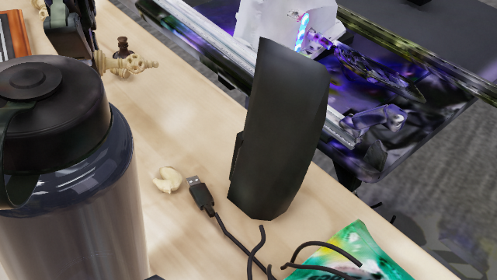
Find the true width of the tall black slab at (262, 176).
6.4 centimetres
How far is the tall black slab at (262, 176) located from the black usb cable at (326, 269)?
10.3 centimetres
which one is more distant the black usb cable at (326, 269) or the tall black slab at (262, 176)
The tall black slab
